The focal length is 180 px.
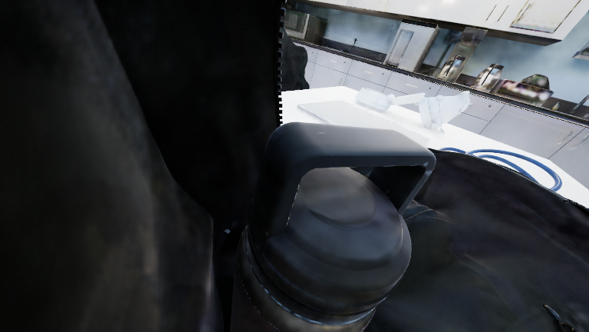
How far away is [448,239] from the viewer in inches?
5.62

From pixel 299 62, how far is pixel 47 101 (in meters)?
0.861

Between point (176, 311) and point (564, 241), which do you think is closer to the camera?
point (176, 311)

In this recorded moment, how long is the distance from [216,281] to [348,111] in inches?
18.44

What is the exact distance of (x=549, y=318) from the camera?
4.18 inches

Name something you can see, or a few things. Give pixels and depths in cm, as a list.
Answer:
- blue coiled cable [555, 188]: 27.0 cm

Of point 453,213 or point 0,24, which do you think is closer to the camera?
point 0,24

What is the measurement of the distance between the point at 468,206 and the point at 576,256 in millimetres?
62

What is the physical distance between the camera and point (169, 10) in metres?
0.074

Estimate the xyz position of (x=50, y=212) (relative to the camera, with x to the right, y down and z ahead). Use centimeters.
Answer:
(-3.6, 0.7, 2.7)

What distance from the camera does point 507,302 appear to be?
11.1 centimetres

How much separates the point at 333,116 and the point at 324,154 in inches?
15.85

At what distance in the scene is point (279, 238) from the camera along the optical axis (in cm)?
6.5

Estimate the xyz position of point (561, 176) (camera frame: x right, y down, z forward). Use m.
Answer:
(0.694, 0.027, 0.479)

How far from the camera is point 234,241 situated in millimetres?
224

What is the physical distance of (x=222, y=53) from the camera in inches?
3.75

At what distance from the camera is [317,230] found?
0.066 meters

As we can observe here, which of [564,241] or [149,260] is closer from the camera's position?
[149,260]
